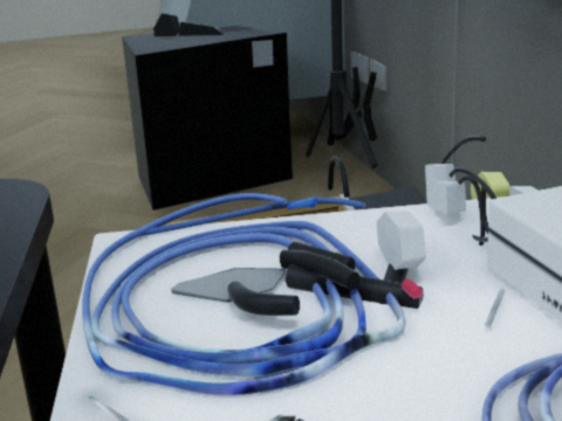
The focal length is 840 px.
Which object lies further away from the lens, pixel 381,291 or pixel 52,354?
pixel 52,354
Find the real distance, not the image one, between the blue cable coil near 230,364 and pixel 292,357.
3.5 centimeters
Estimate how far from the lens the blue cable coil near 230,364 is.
46.8 centimeters
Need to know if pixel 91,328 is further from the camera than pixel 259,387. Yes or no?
yes
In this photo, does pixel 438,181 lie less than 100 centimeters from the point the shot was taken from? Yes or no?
yes
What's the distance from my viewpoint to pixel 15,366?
181.1 centimeters
